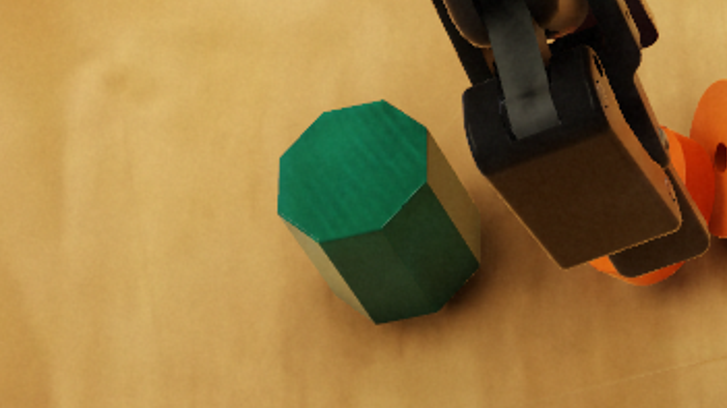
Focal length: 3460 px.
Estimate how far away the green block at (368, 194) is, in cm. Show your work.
Actual size: about 5.4 cm
Opposite edges: (315, 120), (447, 304)
Apparent size = sqrt((447 - 315)^2 + (304 - 120)^2) = 226 px
Depth = focal length * actual size / apparent size = 3460 * 5.4 / 226 = 82.7 cm
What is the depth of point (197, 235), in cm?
85.4
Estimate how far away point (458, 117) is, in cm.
85.2
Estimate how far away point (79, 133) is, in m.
0.89
